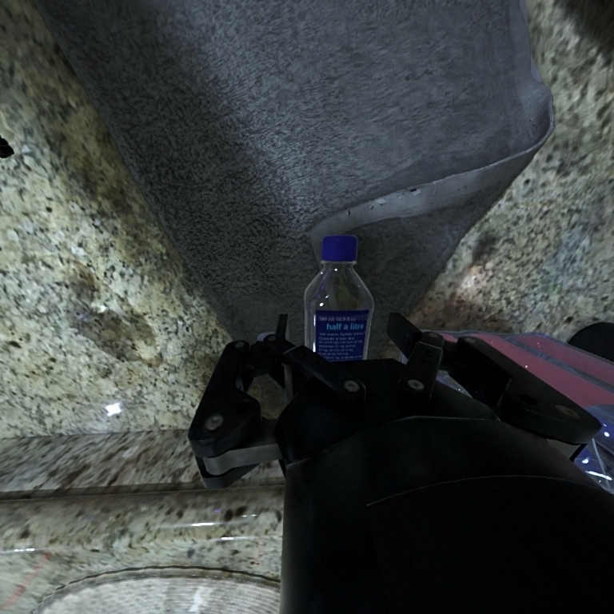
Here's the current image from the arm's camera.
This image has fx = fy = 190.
measured depth of point <31, 257> = 19.6 cm
approach-axis distance from the jaw tips to point <11, 105> = 6.0 cm
up/down move to align with point <47, 401> (tool frame) = 14.8 cm down
camera range to point <47, 401> = 26.1 cm
point <47, 401> lateral offset from jaws = 38.9 cm to the left
point <31, 257> side-to-side offset from the fingertips = 31.5 cm to the left
